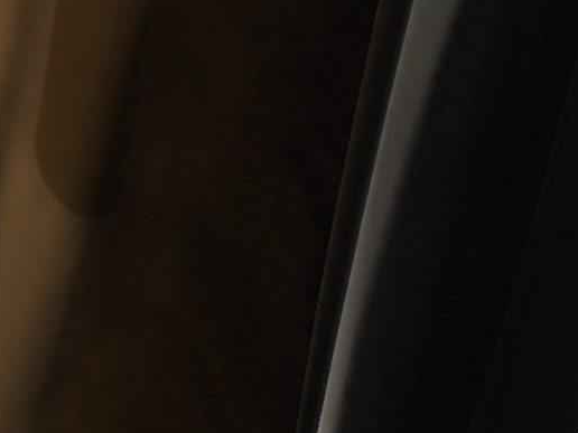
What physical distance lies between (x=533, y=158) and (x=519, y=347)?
0.075m

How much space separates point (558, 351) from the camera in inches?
4.79

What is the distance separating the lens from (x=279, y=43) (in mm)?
137

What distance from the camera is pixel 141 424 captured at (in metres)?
0.122

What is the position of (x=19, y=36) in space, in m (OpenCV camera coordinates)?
(-0.029, -0.020, 0.091)

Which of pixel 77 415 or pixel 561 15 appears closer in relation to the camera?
pixel 77 415

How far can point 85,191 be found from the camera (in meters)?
0.102

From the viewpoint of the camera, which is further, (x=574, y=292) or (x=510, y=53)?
(x=510, y=53)

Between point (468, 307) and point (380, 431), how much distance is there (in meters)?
0.045

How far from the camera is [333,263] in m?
0.091

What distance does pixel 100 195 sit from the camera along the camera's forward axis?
0.341 ft

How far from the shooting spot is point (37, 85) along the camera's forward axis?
93 mm

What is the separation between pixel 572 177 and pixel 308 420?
0.066m

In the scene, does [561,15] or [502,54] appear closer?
[502,54]

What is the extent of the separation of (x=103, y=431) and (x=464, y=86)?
9.3 cm

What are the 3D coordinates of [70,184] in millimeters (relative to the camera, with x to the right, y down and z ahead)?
(-26, -4, 99)

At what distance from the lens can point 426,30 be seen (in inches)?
5.37

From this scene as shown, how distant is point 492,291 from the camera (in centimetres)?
19.5

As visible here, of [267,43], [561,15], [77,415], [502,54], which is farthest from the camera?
[561,15]

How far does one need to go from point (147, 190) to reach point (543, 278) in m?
0.063

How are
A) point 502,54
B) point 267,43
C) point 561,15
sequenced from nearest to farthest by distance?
point 267,43, point 502,54, point 561,15

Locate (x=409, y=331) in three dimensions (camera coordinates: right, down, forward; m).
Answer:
(0.024, 0.023, 0.163)
